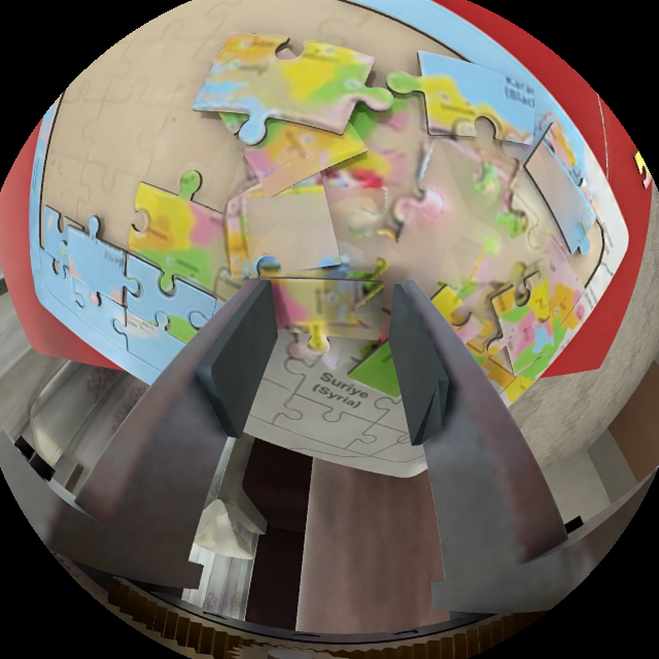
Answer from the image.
> Which is further into the scene, pixel <439, 559> or pixel <217, 214>?
Pixel <439, 559>
> Estimate the distance from the camera to pixel <269, 438>.
Roughly 13.3cm
> how far away is pixel <401, 178> from the camera in this shot
Roughly 6.2cm
> What's the distance from my viewpoint to pixel <357, 186>?
Roughly 6.5cm
> For this image, determine the depth of pixel <297, 518>.
Roughly 70.3cm
> How far does pixel <396, 528> lie from the point of view of this shot?
Roughly 16.4cm
> Using depth, how far is pixel <396, 528> from pixel <401, 178>?
Roughly 24.8cm
